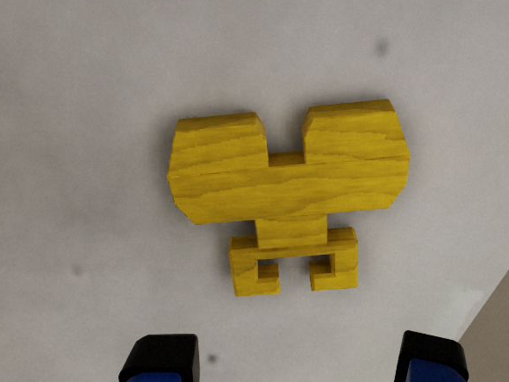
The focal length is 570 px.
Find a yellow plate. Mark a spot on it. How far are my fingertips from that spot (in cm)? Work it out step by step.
Where the fingertips would meet: pixel (267, 357), depth ≈ 10.9 cm
Yellow plate: pixel (225, 184), depth ≈ 12.1 cm
Forward = object depth - fingertip depth = 12.1 - 10.9 = 1.2 cm
Right of the fingertips ≈ -0.9 cm
Down from the fingertips ≈ -3.4 cm
Distance = √(forward² + right² + down²) = √(1.2² + (-0.9)² + (-3.4)²) = 3.7 cm
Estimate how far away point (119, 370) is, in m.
0.165
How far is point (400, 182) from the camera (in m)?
0.120
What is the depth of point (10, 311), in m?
0.152
